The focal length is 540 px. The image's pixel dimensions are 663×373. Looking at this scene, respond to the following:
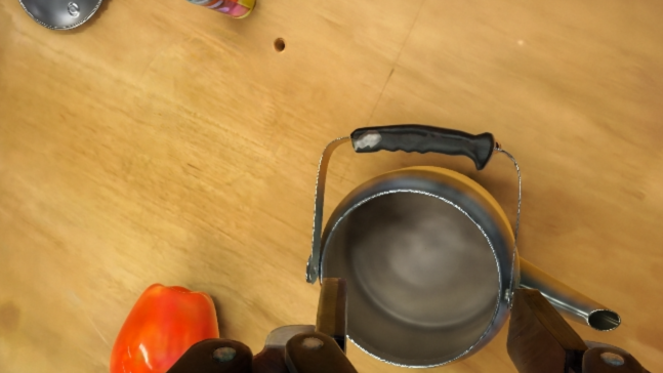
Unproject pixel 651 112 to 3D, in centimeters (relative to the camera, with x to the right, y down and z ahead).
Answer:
(18.2, -4.2, 30.5)

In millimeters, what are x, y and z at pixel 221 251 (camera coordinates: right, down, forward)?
(-82, 49, 403)

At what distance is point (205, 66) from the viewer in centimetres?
39.0

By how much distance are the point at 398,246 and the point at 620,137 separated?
0.488 feet

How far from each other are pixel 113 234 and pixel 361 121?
0.732ft

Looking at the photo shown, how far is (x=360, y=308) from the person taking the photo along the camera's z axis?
0.35 m

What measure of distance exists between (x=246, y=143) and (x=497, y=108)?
173mm

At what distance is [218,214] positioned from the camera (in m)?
0.40

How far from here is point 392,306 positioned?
365 mm

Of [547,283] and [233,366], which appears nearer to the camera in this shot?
[233,366]

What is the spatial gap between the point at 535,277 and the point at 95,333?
0.35m

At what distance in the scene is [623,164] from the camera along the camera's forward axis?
0.31m

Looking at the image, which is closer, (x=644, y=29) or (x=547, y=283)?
(x=547, y=283)

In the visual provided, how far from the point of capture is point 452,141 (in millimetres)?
277

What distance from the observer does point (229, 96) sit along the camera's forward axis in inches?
15.24

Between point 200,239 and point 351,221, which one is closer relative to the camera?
point 351,221

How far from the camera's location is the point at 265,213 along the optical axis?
38.8 cm
